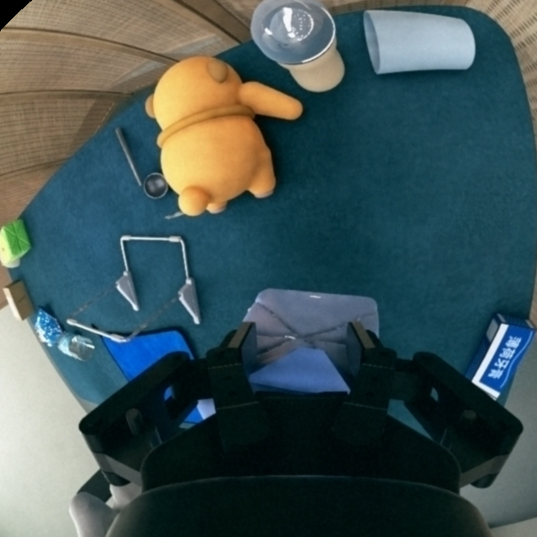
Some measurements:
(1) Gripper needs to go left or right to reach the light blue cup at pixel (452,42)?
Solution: Easy: right.
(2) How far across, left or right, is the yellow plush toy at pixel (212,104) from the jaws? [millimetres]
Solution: Should be 82 mm to the left.
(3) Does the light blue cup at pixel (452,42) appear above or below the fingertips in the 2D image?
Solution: In the 2D image, the light blue cup at pixel (452,42) is above the fingertips.
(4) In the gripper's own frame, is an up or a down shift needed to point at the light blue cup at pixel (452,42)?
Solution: Move the gripper up.
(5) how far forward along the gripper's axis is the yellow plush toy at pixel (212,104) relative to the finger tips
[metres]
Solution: It's 0.102 m.
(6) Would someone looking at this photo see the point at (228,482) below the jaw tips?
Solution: Yes.
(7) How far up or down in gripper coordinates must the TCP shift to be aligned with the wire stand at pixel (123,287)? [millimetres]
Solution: Go 28 mm down.
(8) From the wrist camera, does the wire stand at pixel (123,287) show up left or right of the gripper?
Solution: Easy: left.
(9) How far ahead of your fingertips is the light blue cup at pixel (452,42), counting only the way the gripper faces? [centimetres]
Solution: 5.9 cm in the pointing direction.
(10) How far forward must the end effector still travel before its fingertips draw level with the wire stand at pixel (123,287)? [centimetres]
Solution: 25.9 cm or so.
